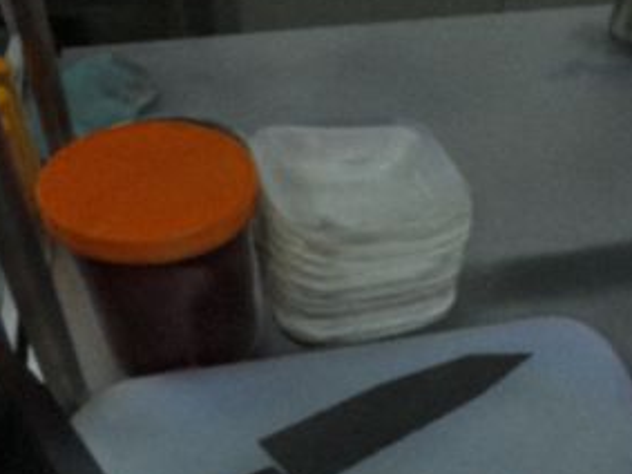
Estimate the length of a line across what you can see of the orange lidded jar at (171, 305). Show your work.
Physical size ≈ 11.8 cm
Edges: (93, 316), (258, 293)
Size in the image = √((258 − 93)² + (316 − 293)²) = 167 px
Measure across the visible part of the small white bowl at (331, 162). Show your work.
Physical size ≈ 14.5 cm
Edges: (263, 191), (459, 172)
Size in the image = √((459 − 263)² + (191 − 172)²) = 197 px
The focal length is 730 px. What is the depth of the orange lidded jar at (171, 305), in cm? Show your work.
Depth = focal length × physical size / size in the image = 730 × 11.8 / 167 = 51.6 cm
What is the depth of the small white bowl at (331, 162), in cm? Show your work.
Depth = focal length × physical size / size in the image = 730 × 14.5 / 197 = 53.7 cm
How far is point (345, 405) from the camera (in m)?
0.46
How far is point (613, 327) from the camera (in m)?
0.61
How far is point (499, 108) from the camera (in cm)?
88.3
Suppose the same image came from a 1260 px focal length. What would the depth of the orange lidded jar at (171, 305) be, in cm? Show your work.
Depth = focal length × physical size / size in the image = 1260 × 11.8 / 167 = 89.0 cm
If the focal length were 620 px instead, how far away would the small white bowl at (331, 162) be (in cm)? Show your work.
Depth = focal length × physical size / size in the image = 620 × 14.5 / 197 = 45.6 cm
